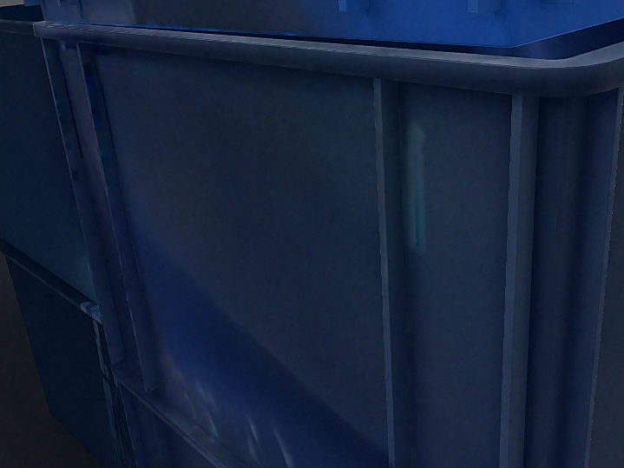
Operator: Depth-wise, the point at (160, 356) or the point at (507, 322): which comes first? Reply in plain English.
Robot: Depth-wise, of the point at (160, 356) and the point at (507, 322), the nearer is the point at (507, 322).
Operator: Depth reading at the point at (357, 427)? Reply in plain English.
Robot: Measured from the camera, the point at (357, 427) is 35.9 cm away.
Operator: From where the camera sits, does the point at (308, 464) lie nearer than the point at (70, 194)? Answer yes or no.
Robot: Yes
Operator: At what distance from the camera does the point at (515, 315) appear? Reply in plain English.
Robot: In camera coordinates, the point at (515, 315) has a depth of 24.3 cm.
Operator: Distance of the point at (187, 398) from the lens? Reply in plain English.
Robot: The point at (187, 398) is at a depth of 51.9 cm.
